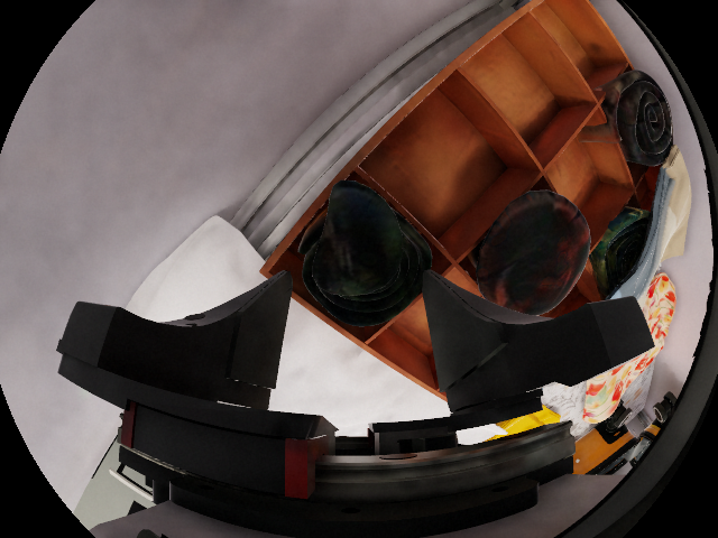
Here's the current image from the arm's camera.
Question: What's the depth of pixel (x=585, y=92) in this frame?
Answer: 105 mm

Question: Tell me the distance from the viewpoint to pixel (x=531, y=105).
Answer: 146 mm

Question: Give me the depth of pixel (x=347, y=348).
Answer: 228 mm

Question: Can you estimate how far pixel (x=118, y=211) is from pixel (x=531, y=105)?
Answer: 263 mm

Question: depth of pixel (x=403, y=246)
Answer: 139 mm

